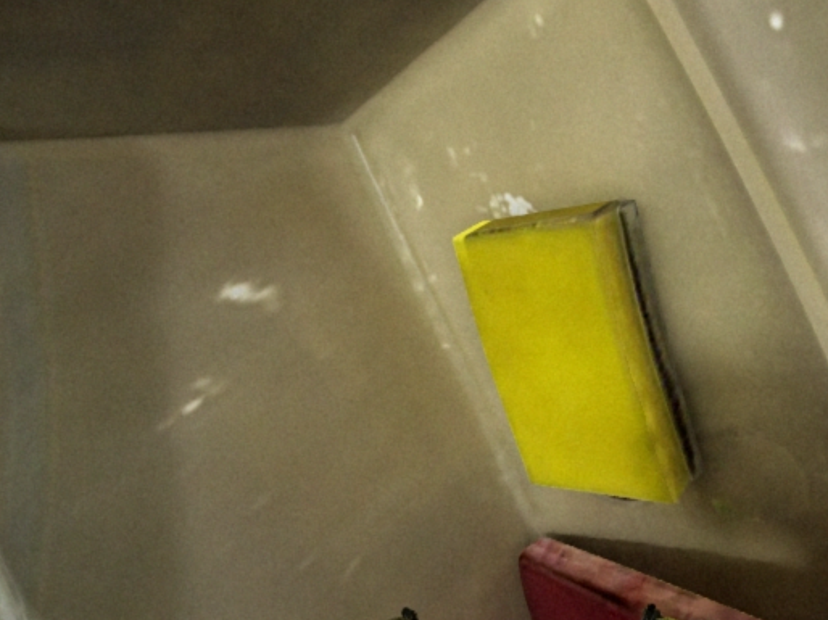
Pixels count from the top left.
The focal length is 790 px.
[request] Need the yellow sponge seen at (569, 414)'s length.
1. 0.12 m 2. 0.21 m
[reply] 1
